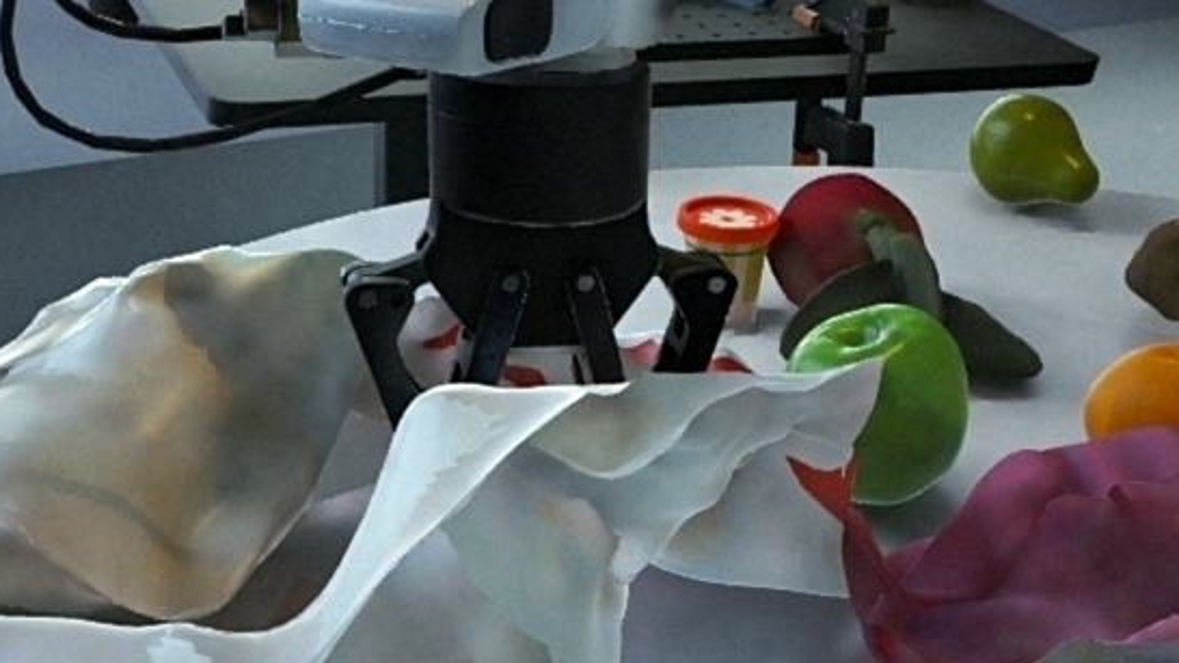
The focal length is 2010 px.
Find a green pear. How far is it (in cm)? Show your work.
Position in the image: (1033, 163)
Edge pixels: (970, 149), (1083, 149)
Size in the image = 1083 - 970 = 113 px
True size: about 6.7 cm
Depth = focal length * true size / size in the image = 2010 * 6.7 / 113 = 119.2 cm
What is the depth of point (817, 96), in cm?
128.6
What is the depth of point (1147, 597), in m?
0.680
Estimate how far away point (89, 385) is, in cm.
71.3
